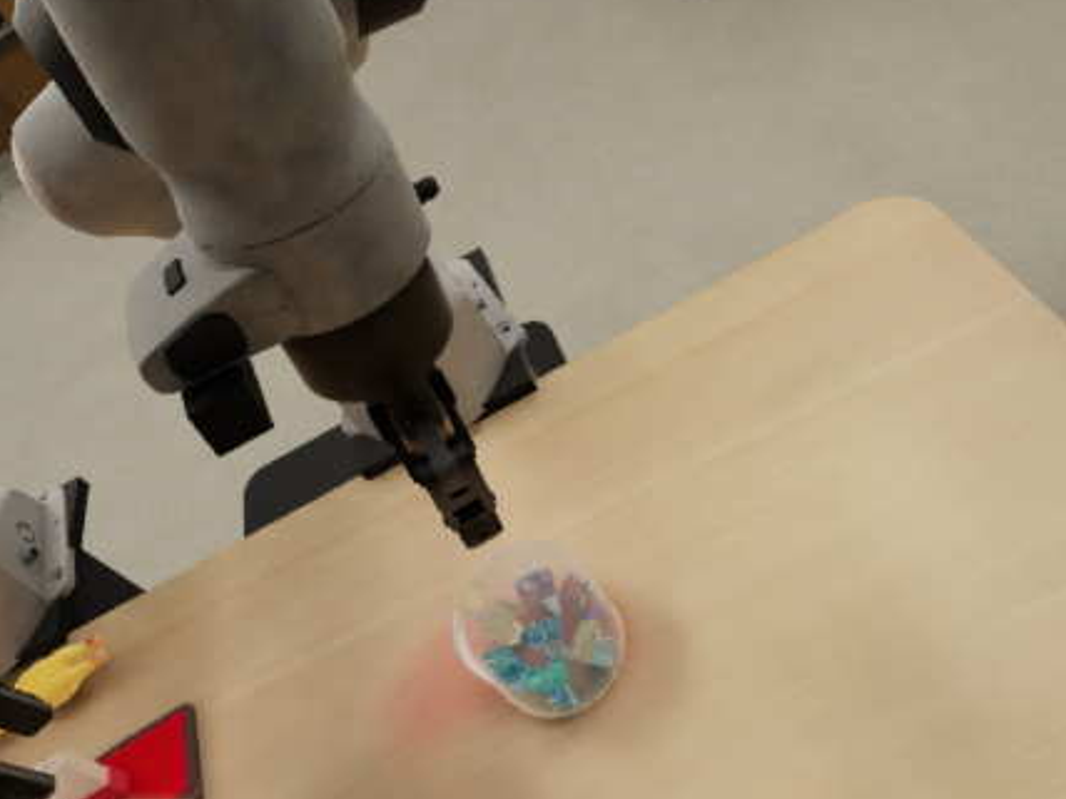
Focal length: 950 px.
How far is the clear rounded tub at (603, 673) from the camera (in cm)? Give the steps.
True size ≈ 8.3 cm
Edge pixels: (528, 711), (620, 618)
Size in the image = sqrt((620 - 528)^2 + (711 - 618)^2) = 131 px
Distance from the camera = focal length * true size / size in the image = 950 * 8.3 / 131 = 60.2 cm
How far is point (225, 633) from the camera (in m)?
0.792
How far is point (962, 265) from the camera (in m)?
0.676
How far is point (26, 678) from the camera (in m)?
0.819
